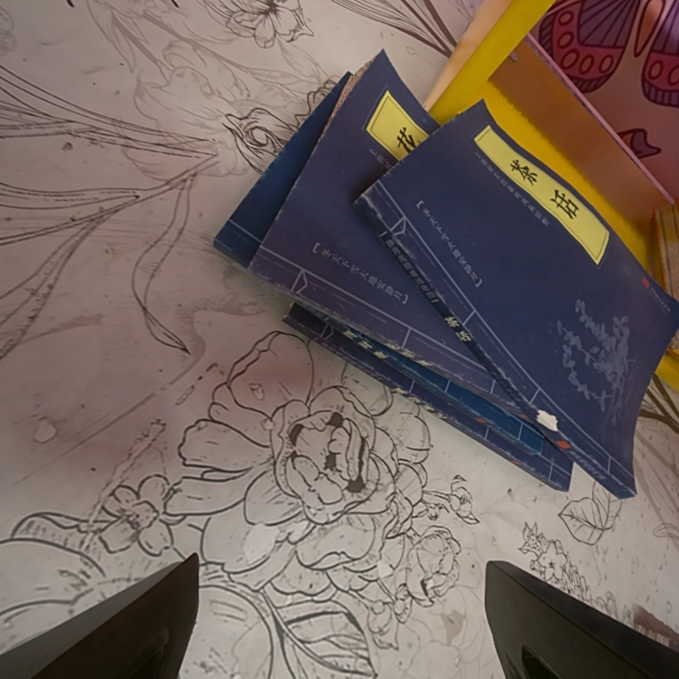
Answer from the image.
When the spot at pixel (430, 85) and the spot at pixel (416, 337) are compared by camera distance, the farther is the spot at pixel (430, 85).
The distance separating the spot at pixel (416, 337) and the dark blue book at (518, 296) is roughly 54 mm.
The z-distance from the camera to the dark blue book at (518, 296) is 146 mm.
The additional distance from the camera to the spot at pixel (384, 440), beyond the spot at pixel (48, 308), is 41 mm.
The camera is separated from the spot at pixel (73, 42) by 131 mm.
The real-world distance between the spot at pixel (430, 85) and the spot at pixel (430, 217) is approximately 165 mm.
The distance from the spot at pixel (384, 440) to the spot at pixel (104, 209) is 149 mm.
